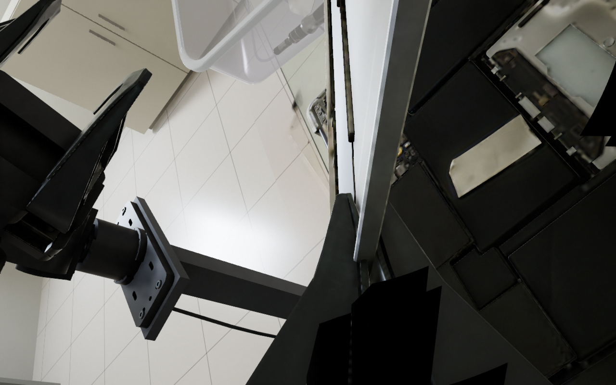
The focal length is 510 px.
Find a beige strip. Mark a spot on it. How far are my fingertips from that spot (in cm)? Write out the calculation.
Where the fingertips would meet: at (355, 217), depth ≈ 11.6 cm
Beige strip: at (493, 151), depth ≈ 29.4 cm
Forward = object depth − fingertip depth = 29.4 − 11.6 = 17.8 cm
Right of the fingertips ≈ 9.5 cm
Down from the fingertips ≈ -2.9 cm
Total distance = √(forward² + right² + down²) = √(17.8² + 9.5² + (-2.9)²) = 20.4 cm
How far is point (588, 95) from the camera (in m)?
0.271
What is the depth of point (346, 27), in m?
0.143
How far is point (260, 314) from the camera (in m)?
1.813
